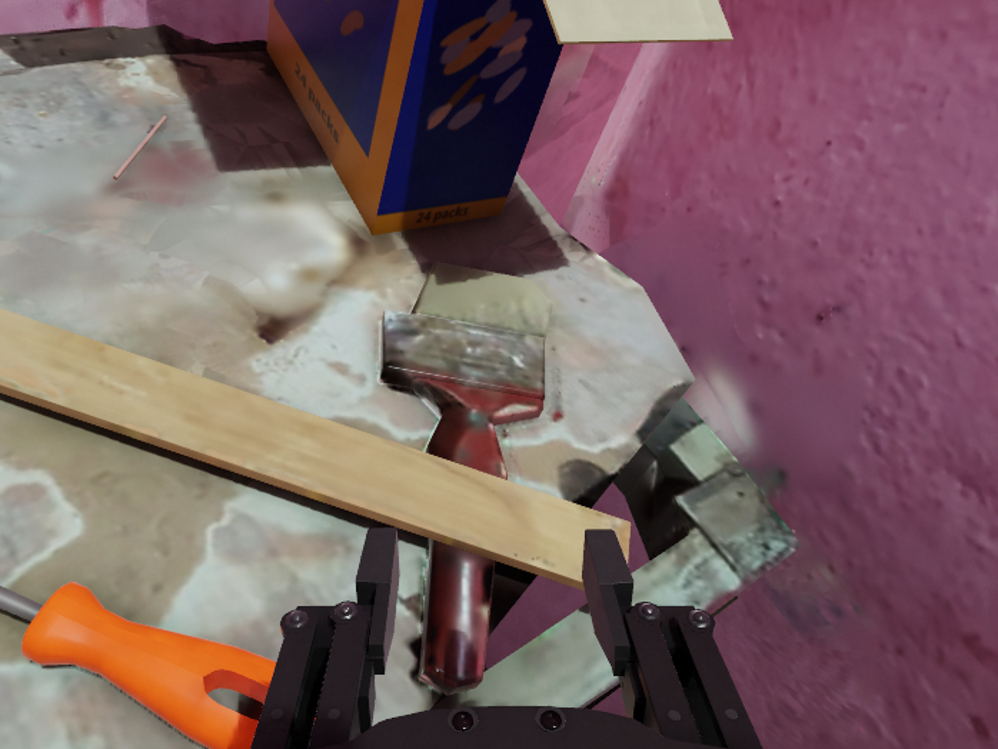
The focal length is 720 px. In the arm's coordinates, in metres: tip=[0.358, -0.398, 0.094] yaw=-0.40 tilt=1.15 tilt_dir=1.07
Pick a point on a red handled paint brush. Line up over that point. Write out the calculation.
Red handled paint brush: pixel (479, 378)
Where the gripper would land: (393, 710)
Gap right in the picture ≈ 0.031 m
Gap up in the picture ≈ 0.157 m
Picture right, in the arm's axes = (cos(yaw), sin(yaw)) = (cos(-0.40), sin(-0.40)) = (0.921, -0.389)
Picture up, in the arm's axes = (-sin(yaw), cos(yaw)) = (0.389, 0.921)
Move = gap right × picture right + gap up × picture up = 0.031 × (0.921, -0.389) + 0.157 × (0.389, 0.921) = (0.090, 0.133) m
New position = tip + move = (0.358, -0.398) + (0.090, 0.133) = (0.448, -0.265) m
Distance to move = √(0.090² + 0.133²) = 0.161 m
Already lined up (within 0.02 m)? 0.161 ≥ 0.02, so no
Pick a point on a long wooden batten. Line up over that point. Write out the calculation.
Long wooden batten: pixel (233, 416)
Where the gripper would land: (393, 710)
Gap right in the picture ≈ -0.083 m
Gap up in the picture ≈ 0.108 m
Picture right, in the arm's axes = (cos(yaw), sin(yaw)) = (cos(-0.40), sin(-0.40)) = (0.921, -0.389)
Picture up, in the arm's axes = (-sin(yaw), cos(yaw)) = (0.389, 0.921)
Move = gap right × picture right + gap up × picture up = -0.083 × (0.921, -0.389) + 0.108 × (0.389, 0.921) = (-0.034, 0.132) m
New position = tip + move = (0.358, -0.398) + (-0.034, 0.132) = (0.324, -0.266) m
Distance to move = √((-0.034)² + 0.132²) = 0.136 m
Already lined up (within 0.02 m)? 0.136 ≥ 0.02, so no
